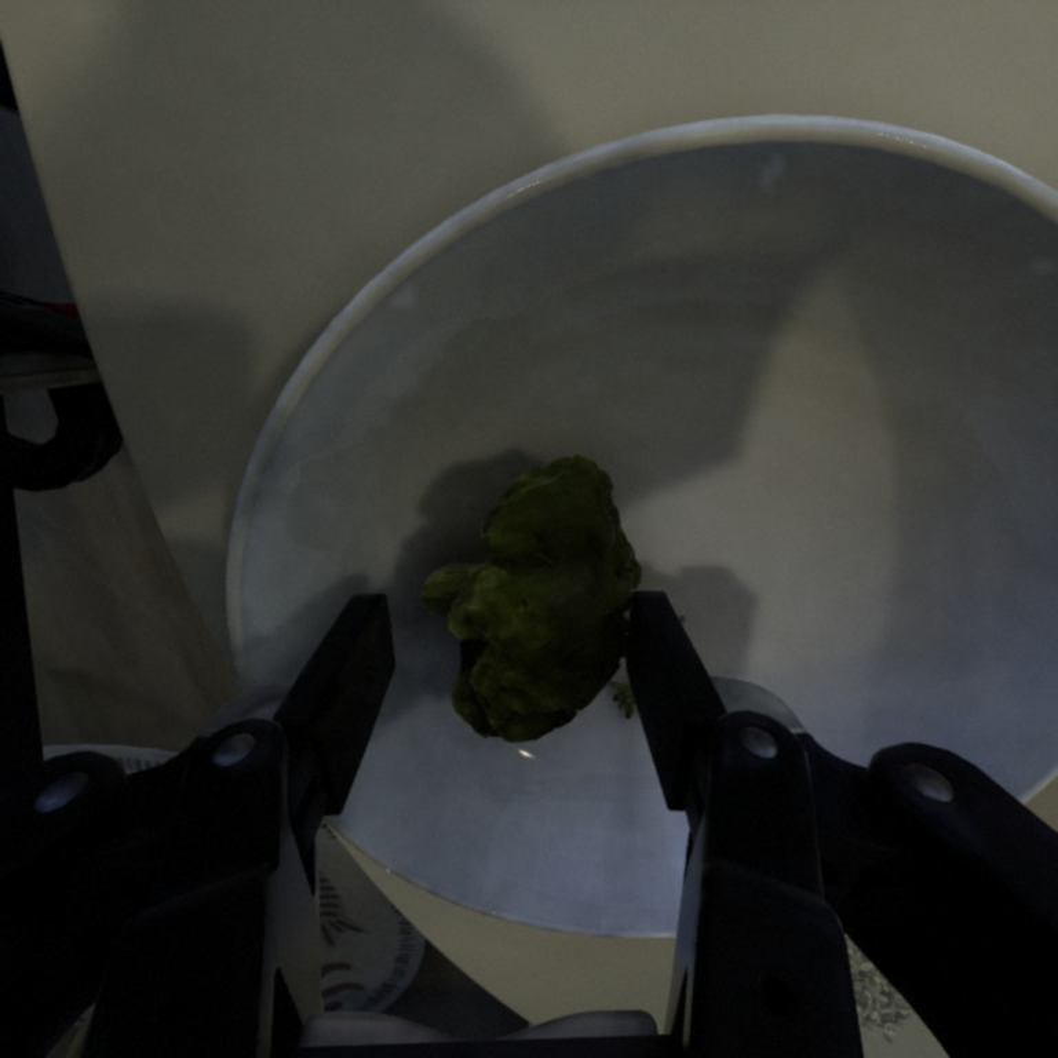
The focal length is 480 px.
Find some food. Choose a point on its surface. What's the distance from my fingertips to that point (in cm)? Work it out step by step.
Where the fingertips would meet: pixel (510, 618), depth ≈ 11.3 cm
Food: pixel (583, 573), depth ≈ 9.4 cm
Ahead = object depth − fingertip depth = 9.4 − 11.3 = -1.9 cm
Right of the fingertips ≈ 1.5 cm
Down from the fingertips ≈ -1.2 cm
Total distance = √(ahead² + right² + down²) = √((-1.9)² + 1.5² + (-1.2)²) = 2.7 cm
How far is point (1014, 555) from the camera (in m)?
0.108
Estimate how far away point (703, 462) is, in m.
0.124
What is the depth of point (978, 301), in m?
0.082
